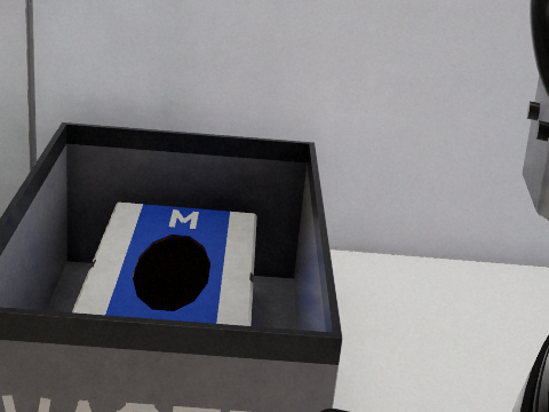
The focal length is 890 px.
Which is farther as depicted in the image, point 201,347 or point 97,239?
point 97,239

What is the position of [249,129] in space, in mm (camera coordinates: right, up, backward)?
(-13, 42, -489)

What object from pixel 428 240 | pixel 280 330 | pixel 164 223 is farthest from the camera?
pixel 428 240

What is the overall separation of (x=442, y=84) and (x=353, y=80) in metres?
0.047

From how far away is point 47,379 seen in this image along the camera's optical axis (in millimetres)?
283

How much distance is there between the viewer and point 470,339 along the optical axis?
0.437m

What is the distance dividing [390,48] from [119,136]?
151 millimetres

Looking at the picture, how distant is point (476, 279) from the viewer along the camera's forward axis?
0.495 metres

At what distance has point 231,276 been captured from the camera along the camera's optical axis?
371mm

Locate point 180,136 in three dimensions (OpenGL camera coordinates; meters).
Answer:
(-0.046, 0.034, -0.433)

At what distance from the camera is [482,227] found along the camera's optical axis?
1.699 ft

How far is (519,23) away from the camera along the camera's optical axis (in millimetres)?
470

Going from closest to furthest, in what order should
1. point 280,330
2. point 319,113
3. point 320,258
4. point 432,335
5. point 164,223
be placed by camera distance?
point 280,330, point 320,258, point 164,223, point 432,335, point 319,113

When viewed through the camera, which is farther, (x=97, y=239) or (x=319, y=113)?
(x=319, y=113)

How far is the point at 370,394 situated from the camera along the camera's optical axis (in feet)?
1.274

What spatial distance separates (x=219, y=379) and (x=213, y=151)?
174 millimetres

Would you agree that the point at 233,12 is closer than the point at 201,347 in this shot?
No

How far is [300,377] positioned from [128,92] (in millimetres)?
242

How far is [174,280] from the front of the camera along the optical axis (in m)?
0.444

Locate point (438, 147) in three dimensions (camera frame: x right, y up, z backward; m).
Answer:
(0.091, 0.033, -0.496)

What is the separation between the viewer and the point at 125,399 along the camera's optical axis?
286mm

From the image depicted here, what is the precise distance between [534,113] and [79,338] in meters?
0.161

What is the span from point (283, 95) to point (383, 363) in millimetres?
156
